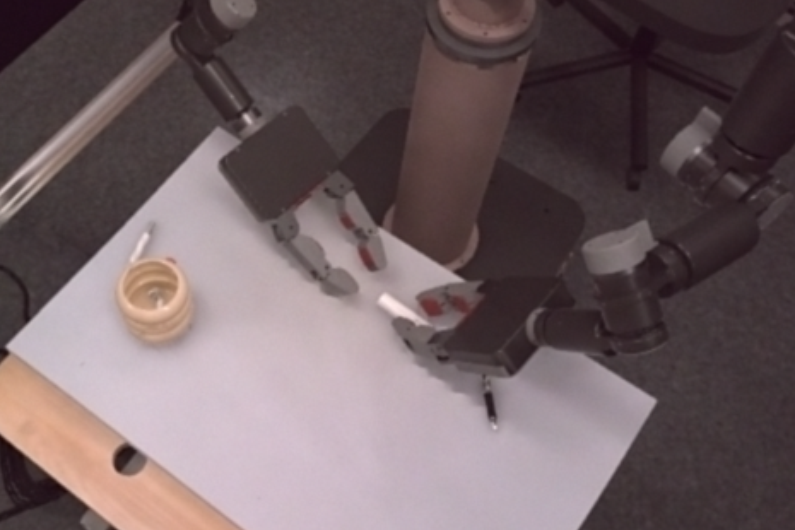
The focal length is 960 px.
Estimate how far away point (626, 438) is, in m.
1.33
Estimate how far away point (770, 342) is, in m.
2.07
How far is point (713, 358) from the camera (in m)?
2.06
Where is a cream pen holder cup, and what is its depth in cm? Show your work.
Location: (154, 322)
Edge pixels: (141, 260), (168, 341)
Span in pixels = √((168 − 141)² + (341 − 260)²) = 85 px
Actual span ≈ 12.4 cm
Distance from the camera = focal length × actual span ÷ span in pixels = 960 × 12.4 ÷ 85 = 140.0 cm
